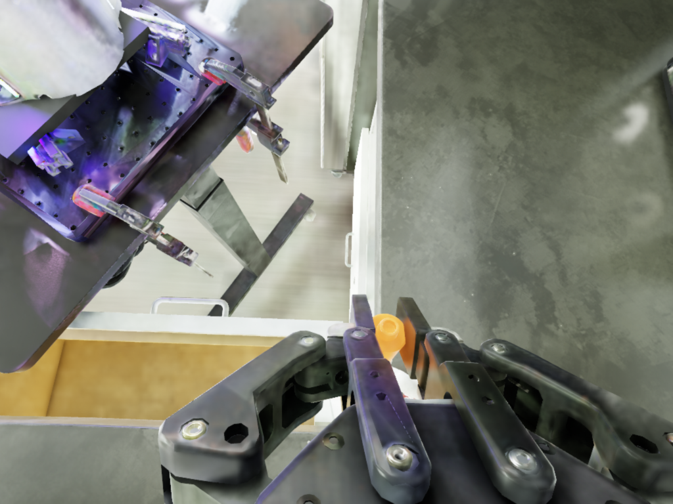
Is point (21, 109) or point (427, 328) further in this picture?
point (21, 109)

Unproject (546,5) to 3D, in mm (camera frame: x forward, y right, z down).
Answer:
(511, 311, -365)

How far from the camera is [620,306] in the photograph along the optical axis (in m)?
0.386

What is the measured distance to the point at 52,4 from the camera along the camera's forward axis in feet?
1.056

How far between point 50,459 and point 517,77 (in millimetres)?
687

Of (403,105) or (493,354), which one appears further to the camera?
(403,105)

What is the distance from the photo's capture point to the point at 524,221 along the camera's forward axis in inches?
16.17

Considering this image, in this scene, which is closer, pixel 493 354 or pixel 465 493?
pixel 465 493

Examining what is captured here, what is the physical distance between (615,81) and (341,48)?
0.532 meters

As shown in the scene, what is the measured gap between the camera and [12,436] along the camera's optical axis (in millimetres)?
325

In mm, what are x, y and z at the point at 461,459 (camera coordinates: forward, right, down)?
(78, 28, 47)

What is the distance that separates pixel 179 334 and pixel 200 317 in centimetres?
4.7

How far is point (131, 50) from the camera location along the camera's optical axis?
0.411m

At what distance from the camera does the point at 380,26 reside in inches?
19.42

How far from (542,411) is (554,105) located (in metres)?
0.486

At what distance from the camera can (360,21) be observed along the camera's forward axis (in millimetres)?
721

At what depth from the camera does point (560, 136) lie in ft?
1.466
